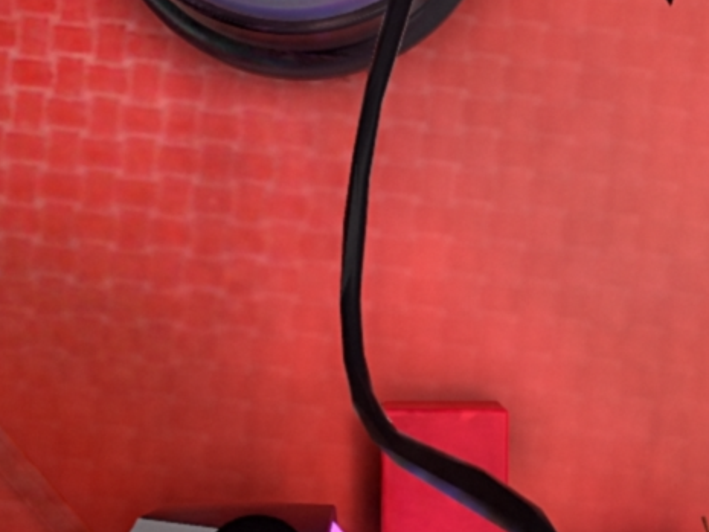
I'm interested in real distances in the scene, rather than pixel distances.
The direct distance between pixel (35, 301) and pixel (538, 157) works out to 11.0cm.
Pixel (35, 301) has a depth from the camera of 19.0cm.
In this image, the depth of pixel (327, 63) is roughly 18.0cm.
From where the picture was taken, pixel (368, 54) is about 17.9cm away.
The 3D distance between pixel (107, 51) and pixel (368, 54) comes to 5.5cm.
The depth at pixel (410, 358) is 18.6cm.
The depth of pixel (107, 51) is 19.0cm.
